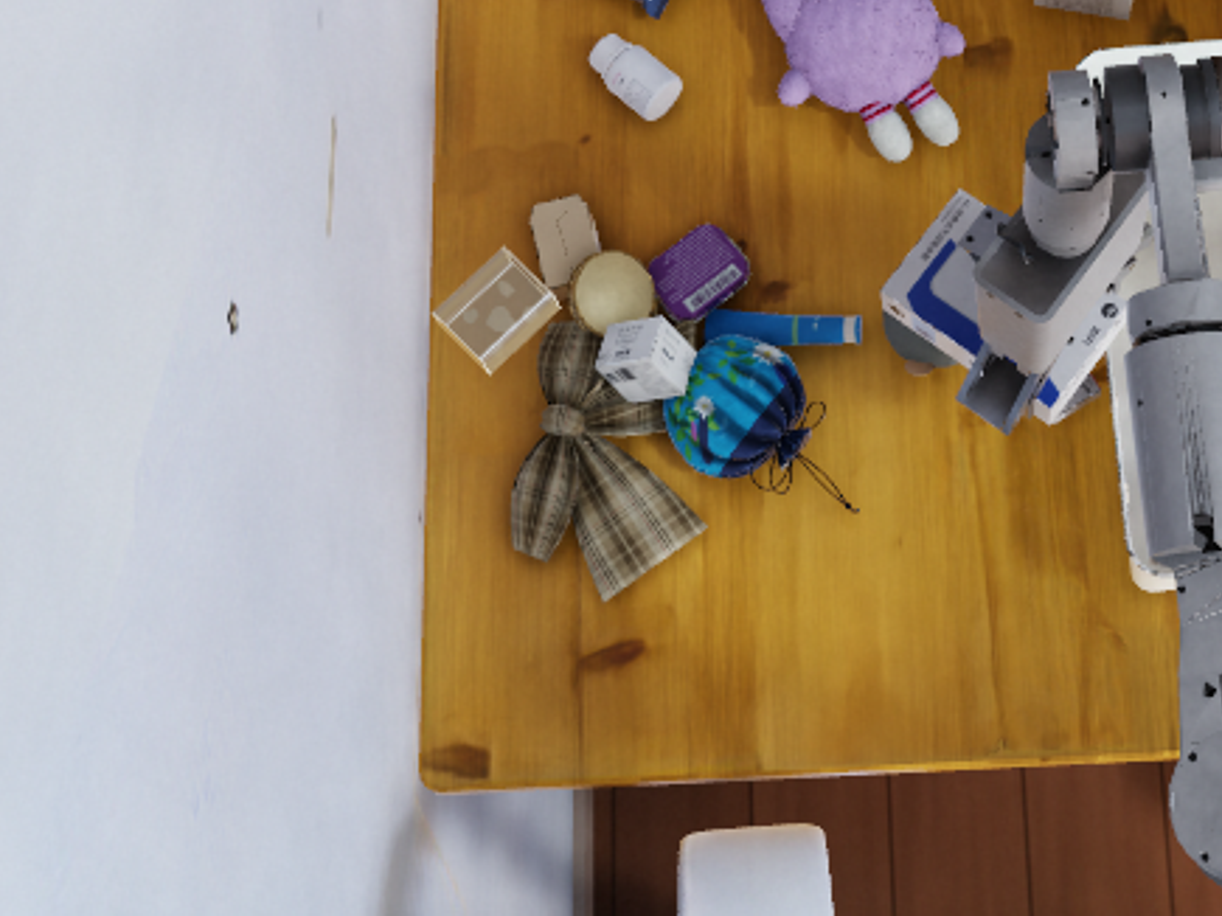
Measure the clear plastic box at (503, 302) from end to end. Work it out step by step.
Real span ≈ 6.0 cm
Edge pixels: (460, 346), (533, 274)
Span in the image = √((533 − 460)² + (346 − 274)²) = 103 px
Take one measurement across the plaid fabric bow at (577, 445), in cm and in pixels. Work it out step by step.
Real span ≈ 14.8 cm
Edge pixels: (541, 343), (626, 584)
Span in the image = √((626 − 541)² + (584 − 343)²) = 256 px
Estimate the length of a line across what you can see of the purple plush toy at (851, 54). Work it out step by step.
Real span ≈ 10.6 cm
Edge pixels: (784, 76), (949, 23)
Span in the image = √((949 − 784)² + (76 − 23)²) = 173 px
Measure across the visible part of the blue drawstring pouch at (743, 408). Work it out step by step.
Real span ≈ 8.5 cm
Edge pixels: (663, 408), (809, 408)
Span in the image = 809 − 663 = 146 px
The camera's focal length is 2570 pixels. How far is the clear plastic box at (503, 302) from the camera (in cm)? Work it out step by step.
Depth = focal length × real span / span in the image = 2570 × 6.0 / 103 = 149.7 cm
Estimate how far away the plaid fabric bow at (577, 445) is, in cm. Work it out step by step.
Depth = focal length × real span / span in the image = 2570 × 14.8 / 256 = 148.6 cm
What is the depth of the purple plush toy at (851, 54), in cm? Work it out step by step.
Depth = focal length × real span / span in the image = 2570 × 10.6 / 173 = 157.5 cm
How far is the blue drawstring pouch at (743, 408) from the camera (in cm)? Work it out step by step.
Depth = focal length × real span / span in the image = 2570 × 8.5 / 146 = 149.6 cm
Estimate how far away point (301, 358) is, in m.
1.253
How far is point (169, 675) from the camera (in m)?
1.020
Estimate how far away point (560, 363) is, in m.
1.504
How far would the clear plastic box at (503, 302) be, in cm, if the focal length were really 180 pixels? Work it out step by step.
Depth = focal length × real span / span in the image = 180 × 6.0 / 103 = 10.5 cm
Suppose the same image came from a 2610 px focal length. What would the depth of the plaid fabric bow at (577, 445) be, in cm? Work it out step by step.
Depth = focal length × real span / span in the image = 2610 × 14.8 / 256 = 150.9 cm
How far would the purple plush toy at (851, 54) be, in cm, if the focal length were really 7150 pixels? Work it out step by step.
Depth = focal length × real span / span in the image = 7150 × 10.6 / 173 = 438.1 cm
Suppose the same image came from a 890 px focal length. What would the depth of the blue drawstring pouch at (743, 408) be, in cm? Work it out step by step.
Depth = focal length × real span / span in the image = 890 × 8.5 / 146 = 51.8 cm
